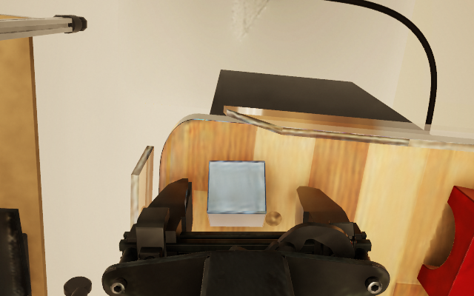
### What's the forward offset of the spot at (286, 212) from the fingertips along the tool axis?
0.014 metres

### What's the forward offset of the spot at (17, 240) from the fingertips along the tool axis?
0.022 metres

### What's the forward offset of the spot at (262, 173) from the fingertips along the tool axis?
0.008 metres

### How far do I need to slide sideways to line up with the spot at (286, 212)?
Right: 0.024 metres

### How far does the spot at (17, 240) sit to either side of the jaws?
Left: 0.131 metres

### What is the lateral distance, with direction, from the gripper tips to the spot at (262, 173)?
Right: 0.010 metres

